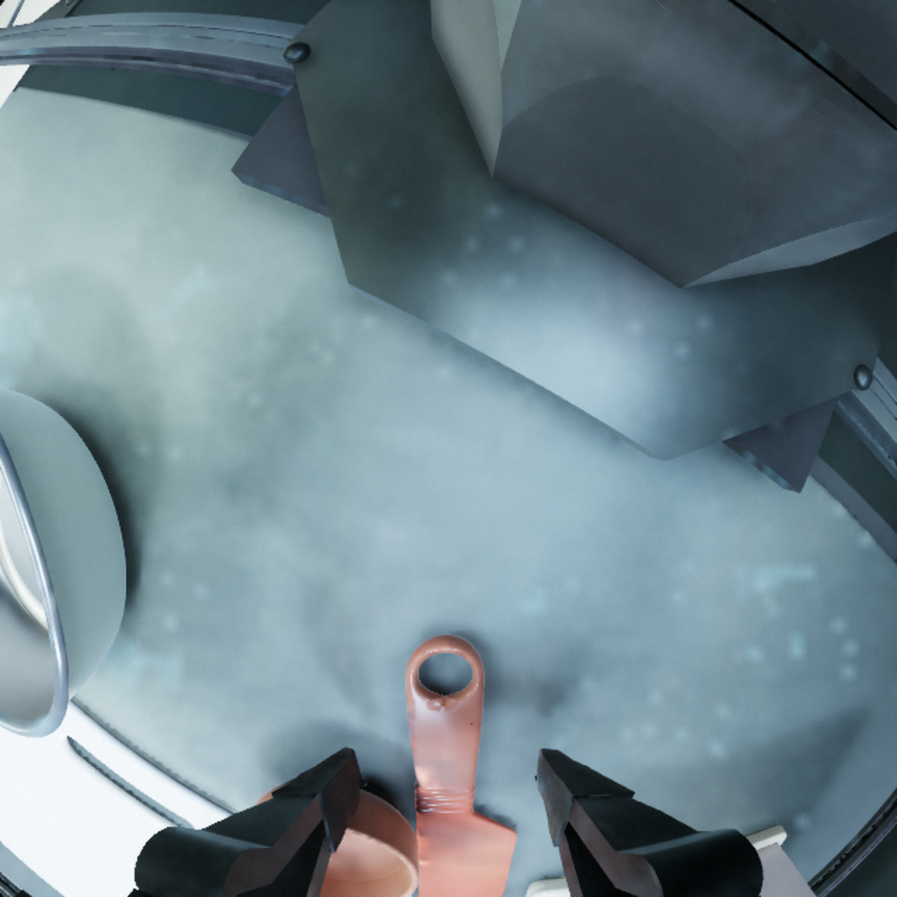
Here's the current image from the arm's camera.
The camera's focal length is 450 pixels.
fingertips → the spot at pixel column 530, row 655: 0.044 meters
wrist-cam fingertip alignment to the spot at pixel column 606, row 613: 0.048 meters to the right and 0.048 meters up
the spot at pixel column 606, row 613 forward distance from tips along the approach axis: 0.007 meters
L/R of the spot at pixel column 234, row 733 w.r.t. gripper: Left
